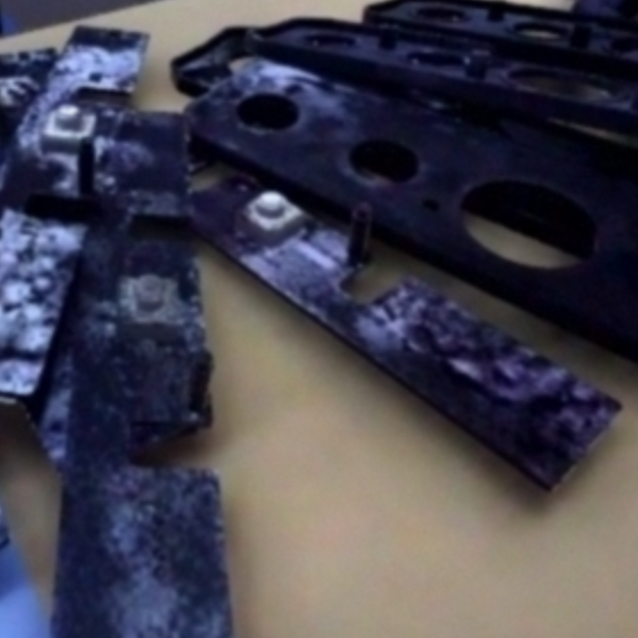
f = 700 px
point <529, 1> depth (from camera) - 30 centimetres
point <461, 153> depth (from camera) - 19 centimetres
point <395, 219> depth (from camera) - 17 centimetres
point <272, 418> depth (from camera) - 14 centimetres
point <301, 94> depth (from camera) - 20 centimetres
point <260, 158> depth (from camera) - 18 centimetres
